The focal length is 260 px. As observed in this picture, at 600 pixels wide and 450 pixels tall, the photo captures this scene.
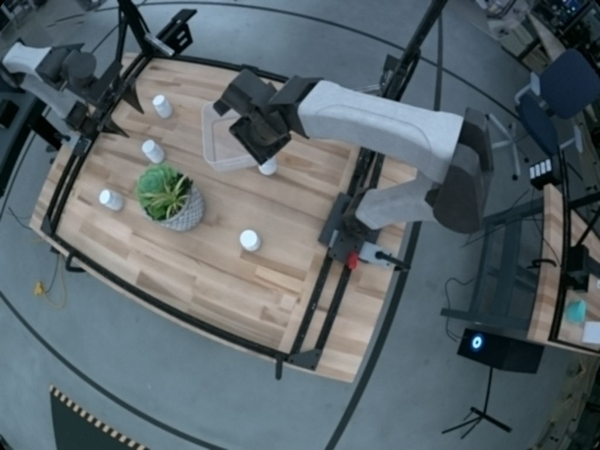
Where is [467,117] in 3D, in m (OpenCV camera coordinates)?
(0.172, -0.110, 0.207)

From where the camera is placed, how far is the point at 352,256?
59.2 centimetres

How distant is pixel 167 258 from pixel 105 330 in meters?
1.194

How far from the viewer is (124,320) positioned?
121.4 centimetres

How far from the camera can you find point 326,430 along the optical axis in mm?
1188

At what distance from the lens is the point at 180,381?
3.874ft

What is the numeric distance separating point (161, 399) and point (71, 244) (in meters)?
1.150

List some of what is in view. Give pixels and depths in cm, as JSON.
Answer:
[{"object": "teal tub", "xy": [574, 313], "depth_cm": 59.9}, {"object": "succulent plant", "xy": [157, 189], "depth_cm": 48.4}]

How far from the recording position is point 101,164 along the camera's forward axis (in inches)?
24.98

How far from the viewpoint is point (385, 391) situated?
126.3 cm

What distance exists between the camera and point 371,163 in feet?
2.099

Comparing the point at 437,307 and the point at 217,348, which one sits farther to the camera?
the point at 437,307

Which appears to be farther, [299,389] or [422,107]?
[422,107]

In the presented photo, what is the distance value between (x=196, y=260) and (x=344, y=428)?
1.398 meters

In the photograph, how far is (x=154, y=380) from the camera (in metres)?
1.161

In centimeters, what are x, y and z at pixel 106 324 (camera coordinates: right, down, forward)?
(-121.1, 62.5, 119.1)

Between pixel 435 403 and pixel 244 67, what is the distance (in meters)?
2.112

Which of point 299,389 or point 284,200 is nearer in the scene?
point 284,200
